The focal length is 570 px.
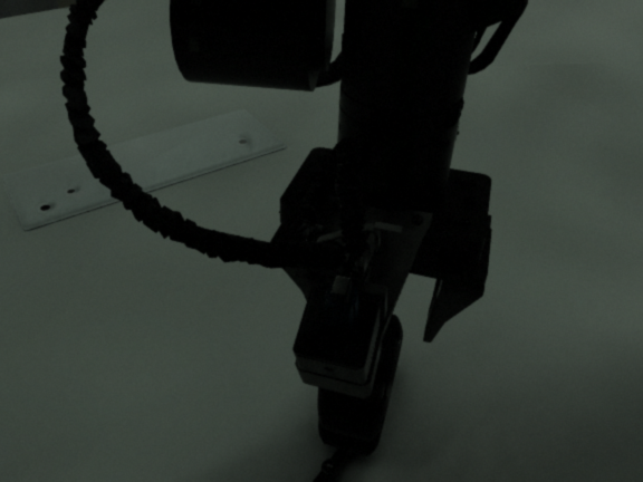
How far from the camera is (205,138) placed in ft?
2.259

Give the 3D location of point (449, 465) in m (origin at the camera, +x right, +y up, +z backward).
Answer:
(0.085, -0.149, -0.382)

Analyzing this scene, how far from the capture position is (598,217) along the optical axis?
1.938 feet

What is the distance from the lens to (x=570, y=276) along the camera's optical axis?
1.718 feet

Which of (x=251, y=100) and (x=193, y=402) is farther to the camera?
(x=251, y=100)

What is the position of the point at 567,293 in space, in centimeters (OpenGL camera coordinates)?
(21.5, -4.6, -50.6)

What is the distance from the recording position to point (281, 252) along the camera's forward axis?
0.194 m

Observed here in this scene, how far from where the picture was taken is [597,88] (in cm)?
81.5

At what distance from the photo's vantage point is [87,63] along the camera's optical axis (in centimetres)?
84.8

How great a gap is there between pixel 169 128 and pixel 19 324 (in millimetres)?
324

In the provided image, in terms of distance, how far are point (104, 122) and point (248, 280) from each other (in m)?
0.347

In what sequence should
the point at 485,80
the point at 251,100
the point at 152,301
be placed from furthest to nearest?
the point at 485,80 > the point at 251,100 > the point at 152,301

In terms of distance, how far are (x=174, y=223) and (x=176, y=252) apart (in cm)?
35.9

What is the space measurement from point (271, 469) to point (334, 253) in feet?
0.720

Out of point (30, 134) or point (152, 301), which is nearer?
point (152, 301)

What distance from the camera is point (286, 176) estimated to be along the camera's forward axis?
0.634 meters

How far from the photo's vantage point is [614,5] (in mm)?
1085

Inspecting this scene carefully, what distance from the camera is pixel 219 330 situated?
1.526ft

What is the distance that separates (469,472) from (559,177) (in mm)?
384

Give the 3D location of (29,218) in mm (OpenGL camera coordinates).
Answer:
(-291, 23, -567)

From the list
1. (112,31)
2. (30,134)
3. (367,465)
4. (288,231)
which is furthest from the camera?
(112,31)

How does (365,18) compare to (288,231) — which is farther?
(288,231)

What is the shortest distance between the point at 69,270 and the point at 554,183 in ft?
1.658
